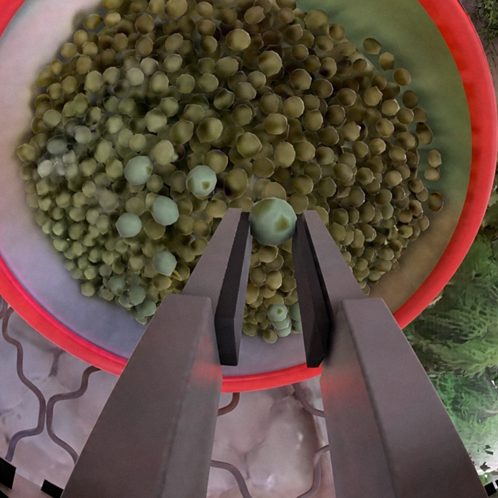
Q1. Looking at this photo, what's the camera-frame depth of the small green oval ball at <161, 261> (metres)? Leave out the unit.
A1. 0.136

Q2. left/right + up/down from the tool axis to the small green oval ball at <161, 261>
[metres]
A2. left by 0.060, down by 0.040

